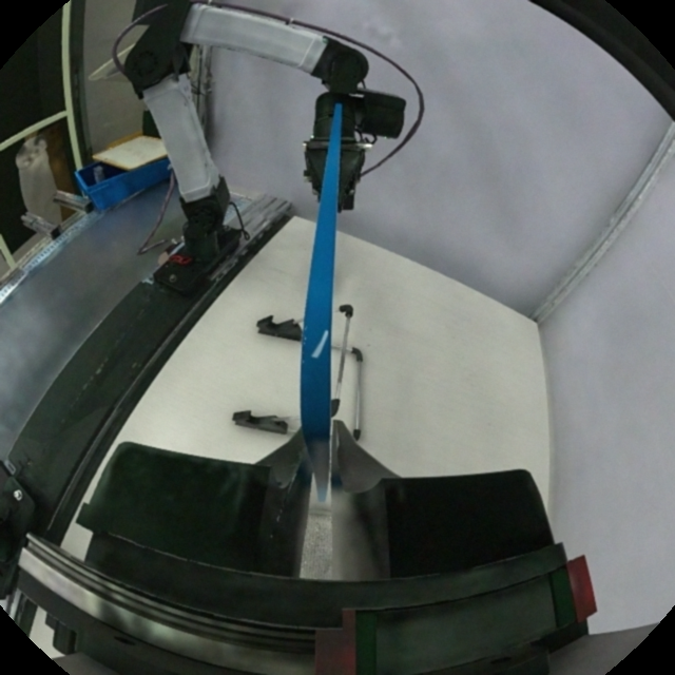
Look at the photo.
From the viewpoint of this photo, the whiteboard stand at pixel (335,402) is 302 mm away.
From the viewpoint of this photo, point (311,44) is 229 mm away.
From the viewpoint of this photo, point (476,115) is 432 mm away.
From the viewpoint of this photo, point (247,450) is 355 mm away.
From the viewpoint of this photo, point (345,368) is 464 mm away.
